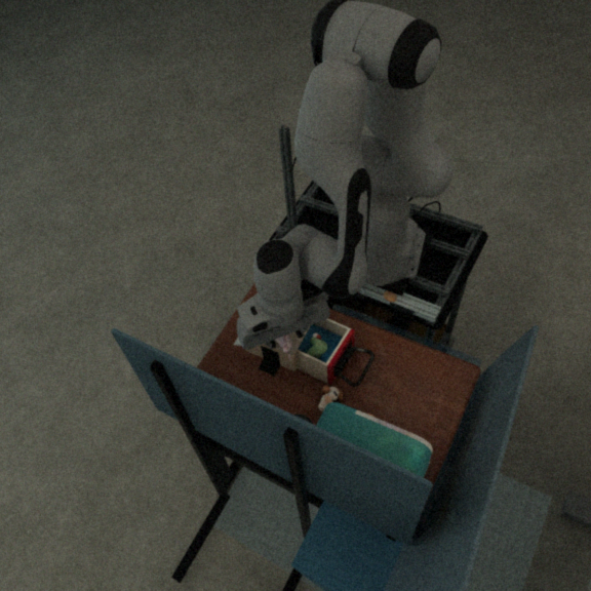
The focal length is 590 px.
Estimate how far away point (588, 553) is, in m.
1.661
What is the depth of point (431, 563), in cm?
111.7
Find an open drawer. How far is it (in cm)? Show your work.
Position in the image: (347, 346)
Opposite edges: (322, 380), (348, 327)
Apparent size = sqrt((348 - 322)^2 + (380 - 327)^2) = 59 px
Actual size ≈ 13.7 cm
Depth = focal length * actual size / apparent size = 590 * 13.7 / 59 = 137.0 cm
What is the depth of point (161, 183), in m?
2.822
